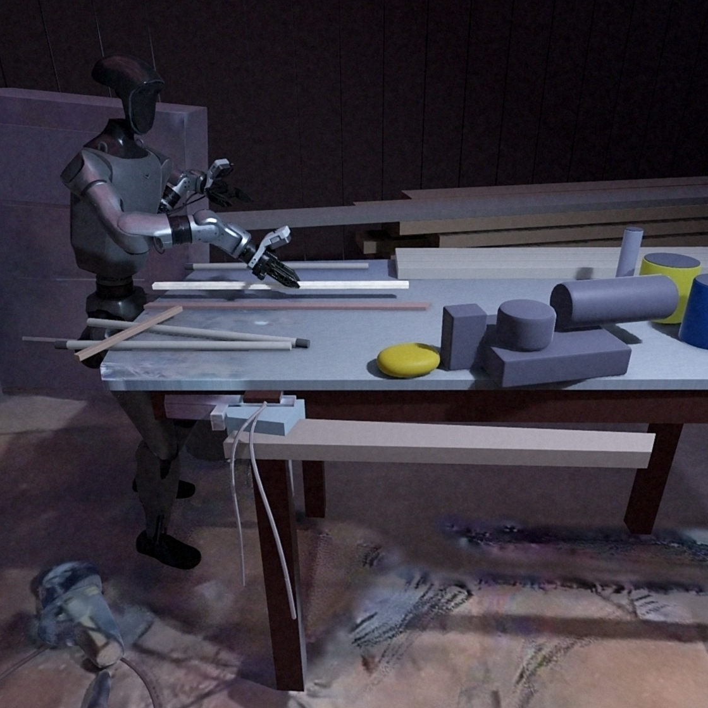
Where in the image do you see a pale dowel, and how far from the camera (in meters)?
[195, 345], 0.991 meters

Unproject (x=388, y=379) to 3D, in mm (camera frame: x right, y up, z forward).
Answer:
(55, -41, 895)

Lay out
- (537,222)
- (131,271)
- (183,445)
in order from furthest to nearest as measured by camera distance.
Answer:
(537,222) > (183,445) > (131,271)

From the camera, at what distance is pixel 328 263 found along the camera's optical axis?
4.601 feet

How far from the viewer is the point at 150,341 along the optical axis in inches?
39.34

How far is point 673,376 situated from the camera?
0.893 metres

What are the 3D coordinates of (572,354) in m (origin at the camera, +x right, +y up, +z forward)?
(0.342, 0.000, 0.859)

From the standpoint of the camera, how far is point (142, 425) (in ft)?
4.424

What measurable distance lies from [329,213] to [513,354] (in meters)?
1.221

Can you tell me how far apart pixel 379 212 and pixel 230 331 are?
102.8 centimetres

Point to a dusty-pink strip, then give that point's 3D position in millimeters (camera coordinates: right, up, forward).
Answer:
[418, 305], at (136, 103, 1159)

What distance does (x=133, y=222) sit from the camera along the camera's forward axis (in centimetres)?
103.8

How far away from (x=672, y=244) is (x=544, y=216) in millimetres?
579

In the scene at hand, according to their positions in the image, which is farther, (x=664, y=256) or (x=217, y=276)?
(x=217, y=276)

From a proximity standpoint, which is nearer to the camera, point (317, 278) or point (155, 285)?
point (155, 285)

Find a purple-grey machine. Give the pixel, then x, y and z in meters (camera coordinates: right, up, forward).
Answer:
(506, 341), at (0.241, 0.020, 0.870)

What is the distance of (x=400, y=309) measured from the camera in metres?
1.156

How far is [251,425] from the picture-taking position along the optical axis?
83.2cm

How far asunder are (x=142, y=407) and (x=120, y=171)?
0.541m

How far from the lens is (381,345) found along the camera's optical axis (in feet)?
3.303

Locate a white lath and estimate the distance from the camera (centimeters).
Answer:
[388, 285], 118.3 centimeters
